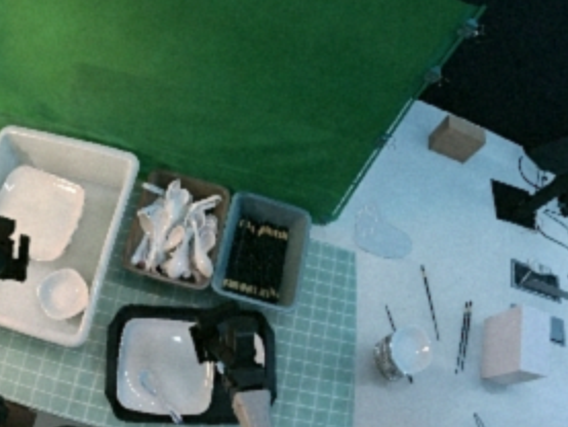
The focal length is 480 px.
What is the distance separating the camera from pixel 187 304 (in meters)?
1.224

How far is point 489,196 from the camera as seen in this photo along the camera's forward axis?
5.591 feet

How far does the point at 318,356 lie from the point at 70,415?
0.671 metres

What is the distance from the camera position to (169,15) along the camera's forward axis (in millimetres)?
804

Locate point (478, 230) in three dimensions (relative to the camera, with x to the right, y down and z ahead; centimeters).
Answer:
(69.6, 5.3, 161.8)

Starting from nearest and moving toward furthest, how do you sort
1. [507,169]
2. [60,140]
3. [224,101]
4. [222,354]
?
[222,354]
[224,101]
[60,140]
[507,169]

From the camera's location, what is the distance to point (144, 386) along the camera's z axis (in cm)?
107.8

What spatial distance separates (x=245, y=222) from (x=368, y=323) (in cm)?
45.9

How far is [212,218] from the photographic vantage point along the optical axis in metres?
1.248

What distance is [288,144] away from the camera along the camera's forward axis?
1.101 m

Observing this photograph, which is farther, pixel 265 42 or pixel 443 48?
pixel 265 42

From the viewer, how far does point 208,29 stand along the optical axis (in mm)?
826

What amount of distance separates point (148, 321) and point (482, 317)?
1.058 m

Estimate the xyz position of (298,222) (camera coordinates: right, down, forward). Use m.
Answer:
(0.041, 0.026, 1.359)

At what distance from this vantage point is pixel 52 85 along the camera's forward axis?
101.8 centimetres

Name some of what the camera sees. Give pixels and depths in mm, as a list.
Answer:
- blue grey bin (245, 206): 1340 mm
- black tray (111, 360): 1073 mm
- grey brown bin (195, 187): 1293 mm
- brown carton (456, 146): 1655 mm
- white square plate (150, 350): 1133 mm

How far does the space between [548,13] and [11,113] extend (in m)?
1.680

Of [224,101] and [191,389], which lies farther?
[191,389]
